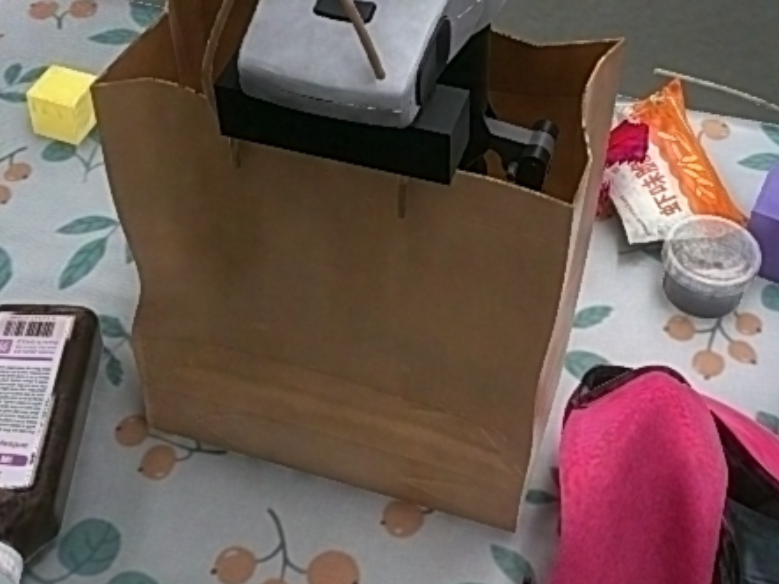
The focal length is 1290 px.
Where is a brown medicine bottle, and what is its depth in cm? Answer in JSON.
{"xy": [27, 352], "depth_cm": 68.2}
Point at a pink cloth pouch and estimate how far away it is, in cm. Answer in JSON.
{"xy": [642, 503], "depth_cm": 60.4}
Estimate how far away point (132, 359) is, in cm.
73.3
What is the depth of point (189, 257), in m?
0.598
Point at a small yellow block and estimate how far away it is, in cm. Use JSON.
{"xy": [55, 104], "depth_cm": 83.8}
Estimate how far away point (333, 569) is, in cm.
64.6
